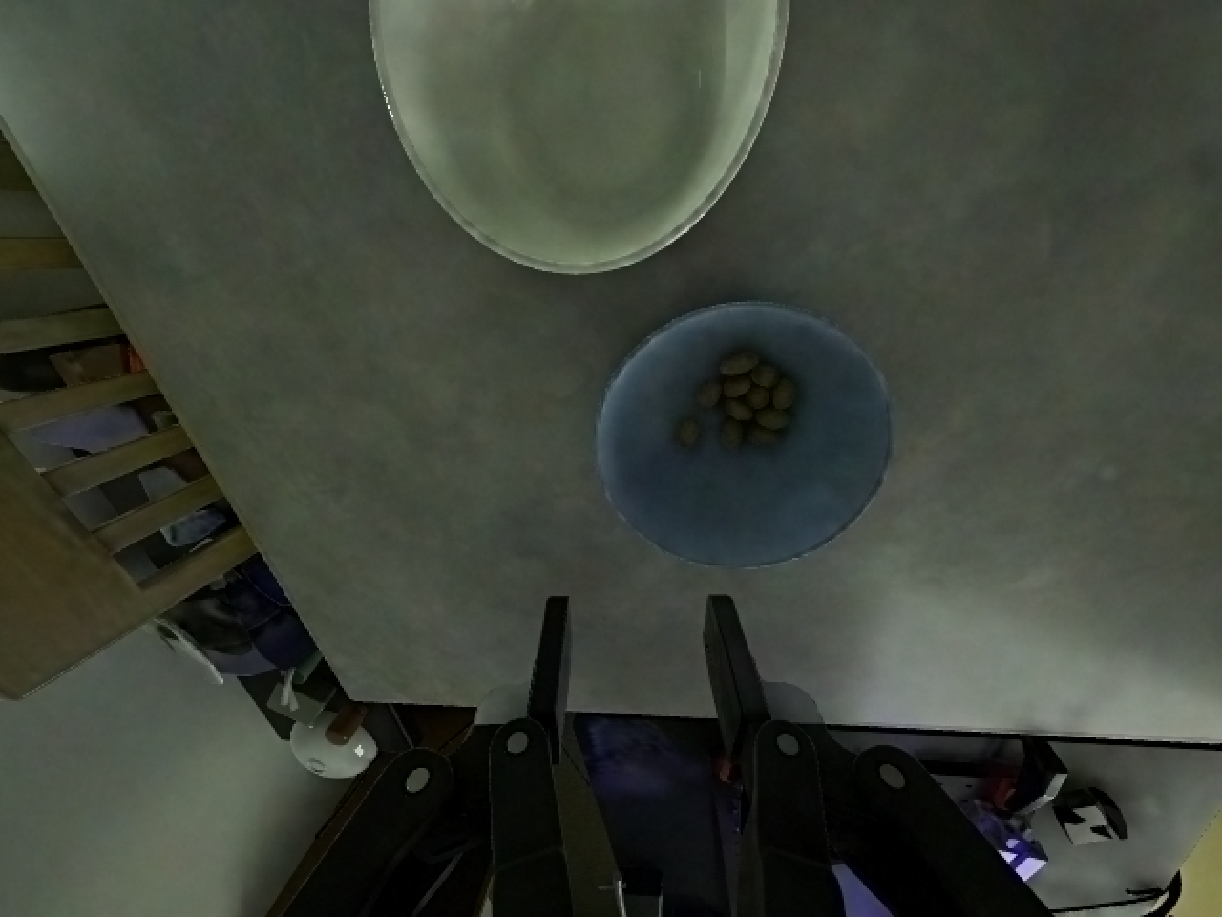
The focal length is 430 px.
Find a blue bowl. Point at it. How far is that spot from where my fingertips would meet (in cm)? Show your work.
Where the fingertips would meet: at (638, 614), depth ≈ 13.6 cm
Blue bowl: at (825, 449), depth ≈ 26.1 cm
Ahead = object depth - fingertip depth = 26.1 - 13.6 = 12.5 cm
Right of the fingertips ≈ 12.1 cm
Down from the fingertips ≈ -5.4 cm
Straight-line distance = √(ahead² + right² + down²) = √(12.5² + 12.1² + (-5.4)²) = 18.2 cm
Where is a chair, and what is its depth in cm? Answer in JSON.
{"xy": [83, 608], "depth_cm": 38.5}
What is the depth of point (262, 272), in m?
0.30
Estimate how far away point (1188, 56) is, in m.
0.19
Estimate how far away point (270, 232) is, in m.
0.29
